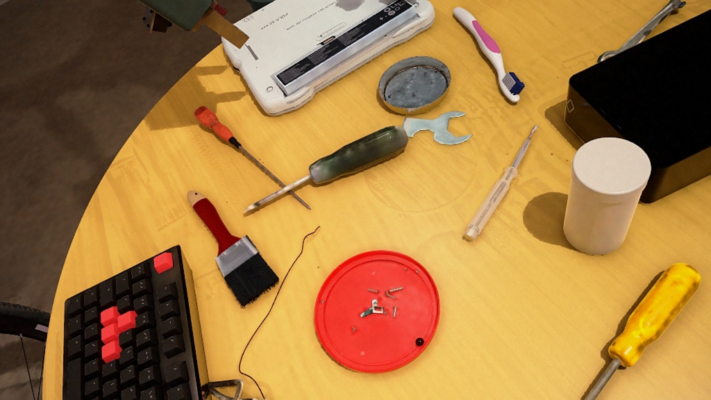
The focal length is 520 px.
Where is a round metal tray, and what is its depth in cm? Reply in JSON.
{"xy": [430, 96], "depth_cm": 62.8}
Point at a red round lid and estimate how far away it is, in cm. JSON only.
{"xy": [369, 346], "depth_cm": 47.4}
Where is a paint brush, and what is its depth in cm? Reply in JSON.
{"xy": [237, 253], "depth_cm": 55.6}
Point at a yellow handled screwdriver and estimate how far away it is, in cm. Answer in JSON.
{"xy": [653, 314], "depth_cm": 40.8}
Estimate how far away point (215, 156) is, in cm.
66.4
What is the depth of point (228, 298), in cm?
54.2
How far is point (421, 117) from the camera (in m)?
0.62
